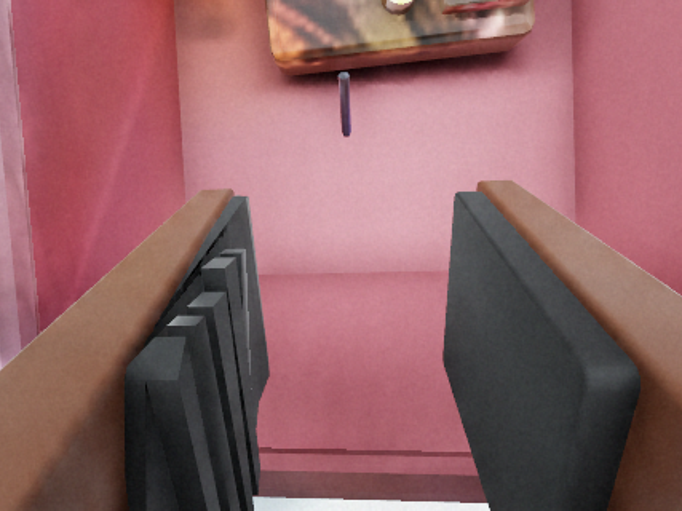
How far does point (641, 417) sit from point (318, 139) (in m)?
0.112

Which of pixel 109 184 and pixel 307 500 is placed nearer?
pixel 109 184

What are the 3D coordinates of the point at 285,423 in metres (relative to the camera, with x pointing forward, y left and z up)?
(0.087, 0.010, -0.030)

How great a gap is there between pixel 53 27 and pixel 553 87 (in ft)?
0.372

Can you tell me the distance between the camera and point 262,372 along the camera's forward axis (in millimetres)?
66

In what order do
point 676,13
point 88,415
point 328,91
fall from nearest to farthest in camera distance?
point 88,415 → point 676,13 → point 328,91

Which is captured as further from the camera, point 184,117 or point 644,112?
point 184,117

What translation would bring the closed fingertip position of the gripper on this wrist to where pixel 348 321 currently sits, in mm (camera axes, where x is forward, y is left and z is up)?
(49, 0, -11)

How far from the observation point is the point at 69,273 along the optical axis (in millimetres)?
88

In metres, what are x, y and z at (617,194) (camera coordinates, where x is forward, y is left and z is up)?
(0.117, -0.063, 0.014)

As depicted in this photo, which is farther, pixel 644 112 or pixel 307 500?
pixel 307 500

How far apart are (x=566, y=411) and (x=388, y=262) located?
0.104m

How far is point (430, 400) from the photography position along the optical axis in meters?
0.092

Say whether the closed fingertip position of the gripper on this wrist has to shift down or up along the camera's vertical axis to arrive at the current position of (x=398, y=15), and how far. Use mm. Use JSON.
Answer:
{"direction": "up", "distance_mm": 58}

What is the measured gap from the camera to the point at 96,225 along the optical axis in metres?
0.096

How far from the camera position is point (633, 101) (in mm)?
109

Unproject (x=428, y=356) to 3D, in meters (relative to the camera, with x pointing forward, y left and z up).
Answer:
(0.103, -0.018, -0.021)

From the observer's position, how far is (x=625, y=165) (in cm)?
11.3

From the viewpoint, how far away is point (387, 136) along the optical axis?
0.430 ft

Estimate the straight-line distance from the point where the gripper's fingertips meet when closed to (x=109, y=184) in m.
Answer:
0.062

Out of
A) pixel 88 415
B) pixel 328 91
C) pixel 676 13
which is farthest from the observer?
pixel 328 91

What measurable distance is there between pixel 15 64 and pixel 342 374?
0.076m

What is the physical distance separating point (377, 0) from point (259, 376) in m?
0.089

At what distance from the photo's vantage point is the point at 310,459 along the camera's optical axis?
0.078 meters

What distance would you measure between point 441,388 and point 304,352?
0.096 feet

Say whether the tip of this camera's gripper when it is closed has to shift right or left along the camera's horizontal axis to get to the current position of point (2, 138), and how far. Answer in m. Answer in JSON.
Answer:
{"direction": "left", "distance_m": 0.051}

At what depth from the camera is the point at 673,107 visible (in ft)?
0.323
